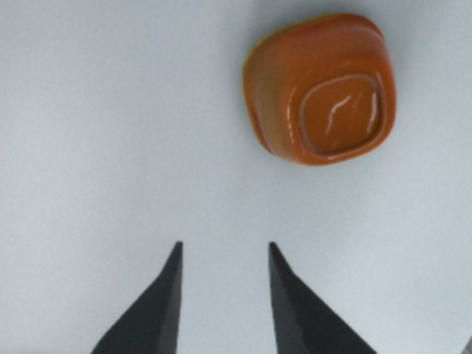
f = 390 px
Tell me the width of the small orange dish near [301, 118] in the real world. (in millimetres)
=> ~89 millimetres
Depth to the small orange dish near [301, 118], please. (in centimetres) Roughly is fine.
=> ~22 centimetres
